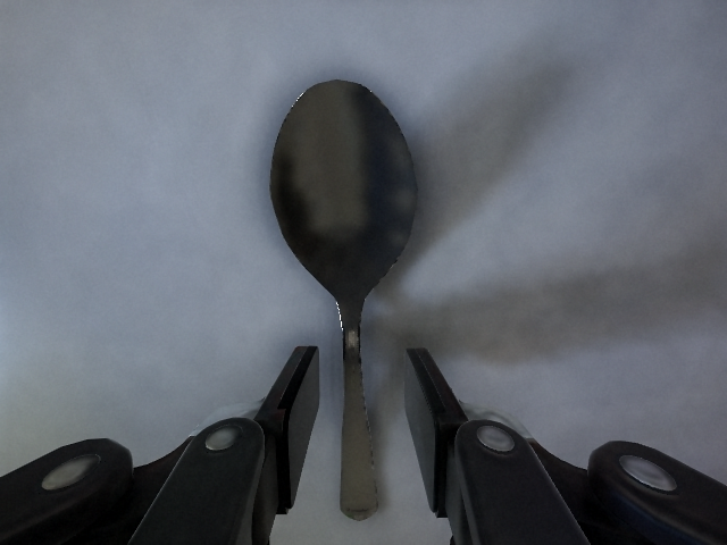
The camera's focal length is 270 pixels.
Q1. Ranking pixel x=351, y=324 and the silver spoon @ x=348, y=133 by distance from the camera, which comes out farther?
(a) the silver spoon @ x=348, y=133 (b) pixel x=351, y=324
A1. b

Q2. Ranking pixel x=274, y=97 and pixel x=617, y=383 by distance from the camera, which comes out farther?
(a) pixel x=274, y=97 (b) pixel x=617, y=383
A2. b

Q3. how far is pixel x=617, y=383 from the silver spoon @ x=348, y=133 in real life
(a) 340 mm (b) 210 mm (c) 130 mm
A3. c

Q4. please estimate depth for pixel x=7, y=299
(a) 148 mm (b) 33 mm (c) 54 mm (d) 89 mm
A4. d

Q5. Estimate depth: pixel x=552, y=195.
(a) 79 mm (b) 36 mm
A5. a

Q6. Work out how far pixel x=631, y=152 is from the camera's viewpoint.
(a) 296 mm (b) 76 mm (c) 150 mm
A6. b

